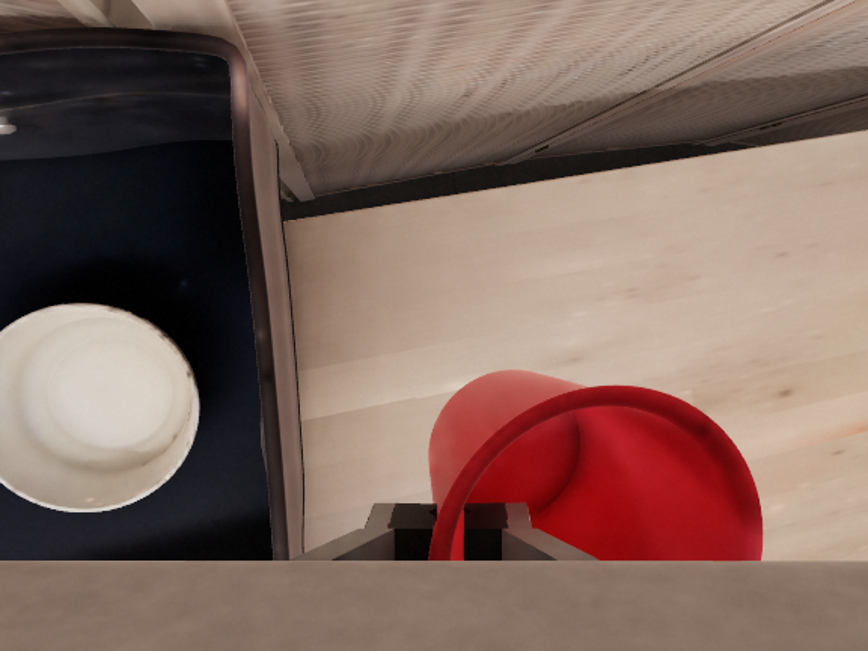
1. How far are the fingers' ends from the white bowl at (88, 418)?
approximately 12.7 in
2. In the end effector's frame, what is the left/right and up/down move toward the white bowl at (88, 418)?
8.7 in to the left / 1.4 in down
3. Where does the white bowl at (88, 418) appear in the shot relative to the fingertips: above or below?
above
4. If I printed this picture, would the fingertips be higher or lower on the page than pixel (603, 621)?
higher
